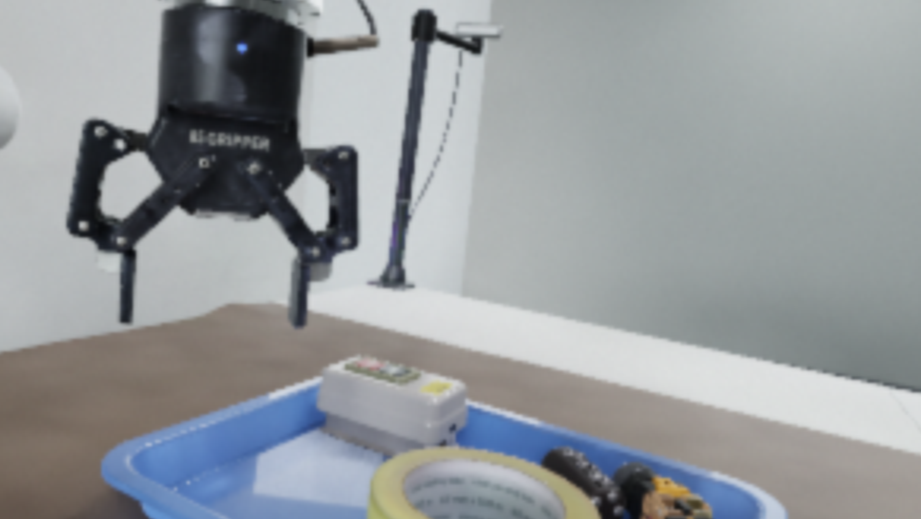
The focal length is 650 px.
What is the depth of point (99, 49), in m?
1.316
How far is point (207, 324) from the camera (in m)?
0.802
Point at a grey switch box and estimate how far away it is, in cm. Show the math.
Position in the image: (435, 416)
Edge pixels: (320, 391), (461, 427)
Apparent span = sqrt((461 - 320)^2 + (427 - 391)^2) = 146 px
Actual span: about 10.8 cm
Distance = focal length * actual span / apparent span = 650 * 10.8 / 146 = 48.1 cm
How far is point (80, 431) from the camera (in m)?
0.473
